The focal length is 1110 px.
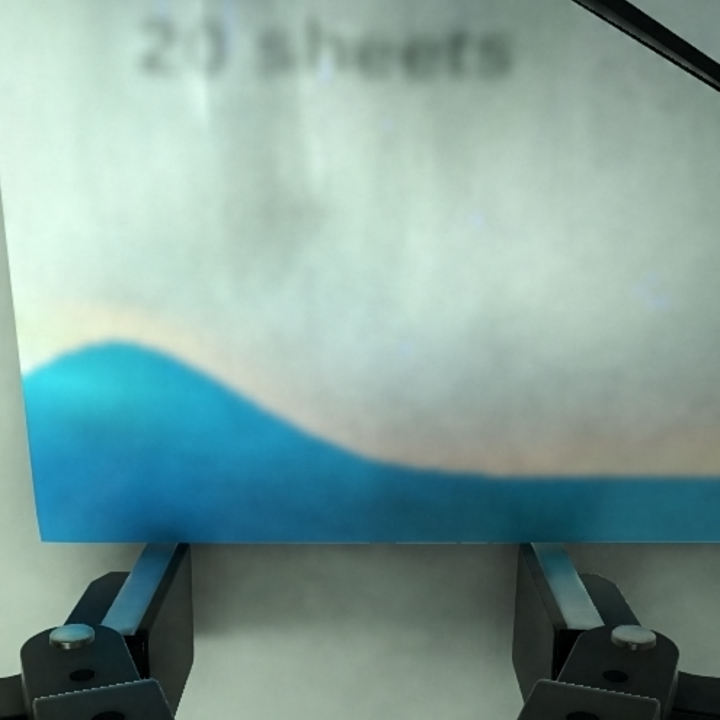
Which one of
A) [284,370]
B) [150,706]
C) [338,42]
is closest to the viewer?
[150,706]

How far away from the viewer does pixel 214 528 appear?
17.0cm

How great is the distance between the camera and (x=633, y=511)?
0.551ft

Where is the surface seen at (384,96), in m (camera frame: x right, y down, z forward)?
(0.003, -0.031, 0.133)

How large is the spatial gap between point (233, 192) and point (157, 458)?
0.04 meters

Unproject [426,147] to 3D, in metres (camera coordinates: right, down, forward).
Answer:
(0.008, -0.026, 0.135)

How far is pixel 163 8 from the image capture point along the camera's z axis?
0.422 ft

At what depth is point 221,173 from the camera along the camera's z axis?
13.6 centimetres

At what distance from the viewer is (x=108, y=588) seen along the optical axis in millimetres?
163

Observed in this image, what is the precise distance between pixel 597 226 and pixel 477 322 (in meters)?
0.02

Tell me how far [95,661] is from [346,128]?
70 mm

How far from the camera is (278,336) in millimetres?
150

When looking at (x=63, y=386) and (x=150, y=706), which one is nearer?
(x=150, y=706)

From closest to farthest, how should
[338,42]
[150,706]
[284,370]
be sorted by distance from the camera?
[150,706]
[338,42]
[284,370]

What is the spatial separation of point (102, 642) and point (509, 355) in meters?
0.07

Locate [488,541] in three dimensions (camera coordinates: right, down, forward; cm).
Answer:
(2.0, 2.8, 17.2)

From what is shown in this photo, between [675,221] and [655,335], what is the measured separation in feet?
0.05

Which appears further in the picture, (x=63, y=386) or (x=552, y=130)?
(x=63, y=386)

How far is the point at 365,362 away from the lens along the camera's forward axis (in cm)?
15.1

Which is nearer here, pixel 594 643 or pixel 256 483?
pixel 594 643

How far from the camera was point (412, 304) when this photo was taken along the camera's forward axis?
0.15 meters

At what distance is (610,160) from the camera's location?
0.14 metres
